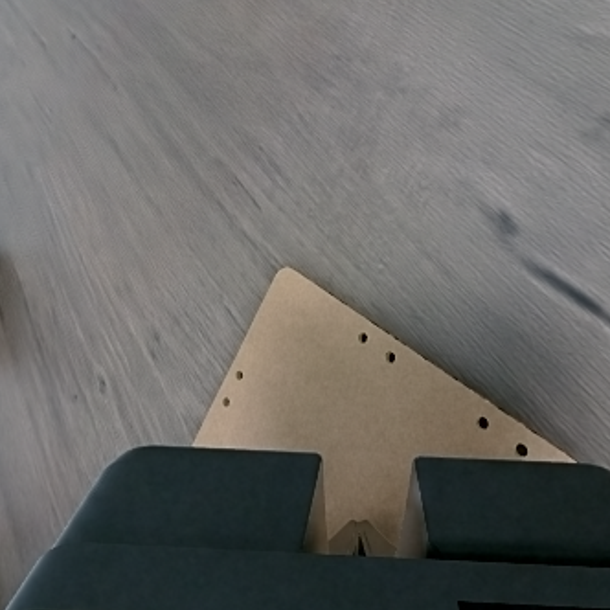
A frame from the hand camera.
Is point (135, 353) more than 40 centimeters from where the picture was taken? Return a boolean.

false

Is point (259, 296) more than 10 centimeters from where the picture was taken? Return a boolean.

true

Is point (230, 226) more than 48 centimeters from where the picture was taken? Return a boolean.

false

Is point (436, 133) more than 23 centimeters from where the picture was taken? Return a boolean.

false

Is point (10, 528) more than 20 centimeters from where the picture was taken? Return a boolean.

true

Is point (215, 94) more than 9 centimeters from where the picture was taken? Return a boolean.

true

